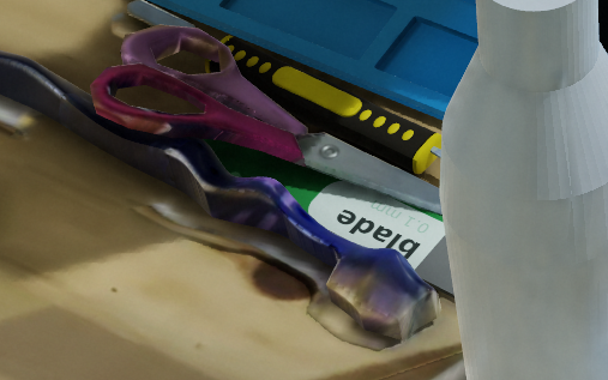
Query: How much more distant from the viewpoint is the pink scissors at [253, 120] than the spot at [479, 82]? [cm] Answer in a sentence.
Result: Seen from the camera, the pink scissors at [253, 120] lies further off than the spot at [479, 82] by about 17.6cm.
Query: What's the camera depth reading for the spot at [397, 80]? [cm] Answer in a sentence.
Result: In this image, the depth of the spot at [397, 80] is roughly 106.9cm.
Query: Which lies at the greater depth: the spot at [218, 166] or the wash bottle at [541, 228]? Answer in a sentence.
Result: Of the pair the spot at [218, 166] and the wash bottle at [541, 228], the one farther out is the spot at [218, 166].
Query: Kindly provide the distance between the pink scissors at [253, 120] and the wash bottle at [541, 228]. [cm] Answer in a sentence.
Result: A straight line from the pink scissors at [253, 120] to the wash bottle at [541, 228] would be 18.7cm long.
